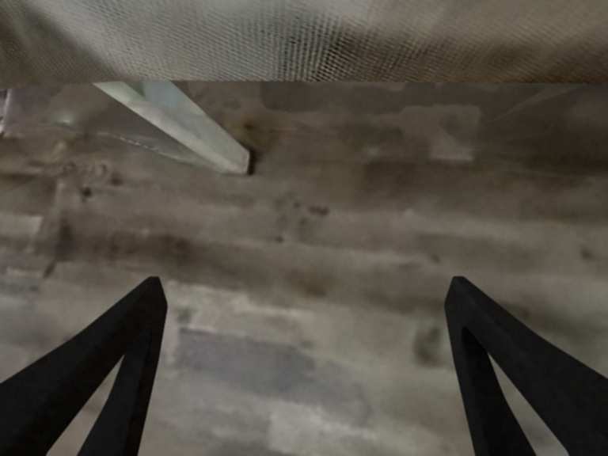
> please estimate depth for the spot at (340, 118)
I need it in mm.
872mm
> Would you say the spot at (136, 261) sits under 600mm away from the camera? (Y/N)
N
> I'm trying to tell which is farther from the camera, the spot at (607, 384) or the spot at (144, 394).
the spot at (144, 394)
> How far would I have to move to get from the spot at (29, 357) to the spot at (136, 261) in a straight line in mm?
346mm
